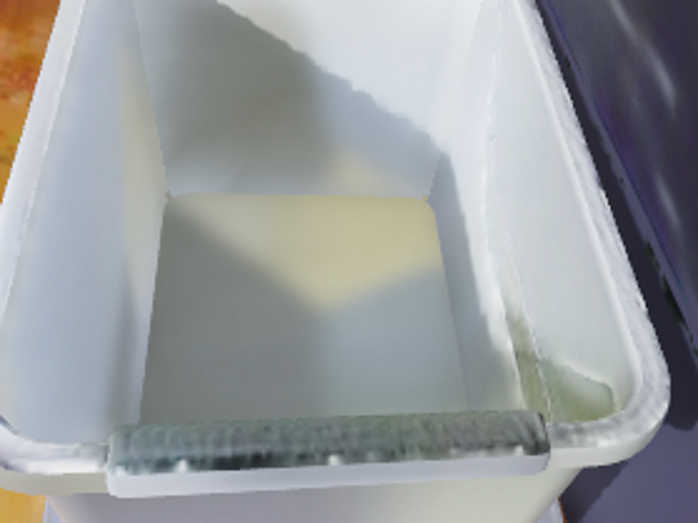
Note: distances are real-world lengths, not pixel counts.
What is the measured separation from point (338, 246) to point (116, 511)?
0.657 ft

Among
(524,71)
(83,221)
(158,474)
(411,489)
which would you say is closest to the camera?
(158,474)

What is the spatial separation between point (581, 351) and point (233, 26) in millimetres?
203

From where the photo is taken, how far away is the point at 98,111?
31.2 centimetres

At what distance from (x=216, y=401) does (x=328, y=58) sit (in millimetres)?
149

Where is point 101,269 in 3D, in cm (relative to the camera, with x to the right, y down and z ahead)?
(-8.0, 0.2, 30.6)

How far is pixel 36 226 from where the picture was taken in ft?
0.79

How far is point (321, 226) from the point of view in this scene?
0.42 m

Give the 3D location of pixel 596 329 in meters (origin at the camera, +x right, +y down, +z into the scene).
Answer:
(0.070, 0.019, 0.245)

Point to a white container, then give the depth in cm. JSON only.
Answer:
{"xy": [226, 379], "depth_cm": 35.7}

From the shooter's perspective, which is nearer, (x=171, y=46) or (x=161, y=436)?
(x=161, y=436)

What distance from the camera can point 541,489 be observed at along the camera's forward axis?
238mm

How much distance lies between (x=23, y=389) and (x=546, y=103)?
179 mm

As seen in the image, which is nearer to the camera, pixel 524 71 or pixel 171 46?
pixel 524 71

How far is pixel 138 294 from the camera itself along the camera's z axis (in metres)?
0.36

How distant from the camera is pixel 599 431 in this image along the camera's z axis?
20.6 cm

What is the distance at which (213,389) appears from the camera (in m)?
0.35

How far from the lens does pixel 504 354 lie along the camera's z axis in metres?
0.32
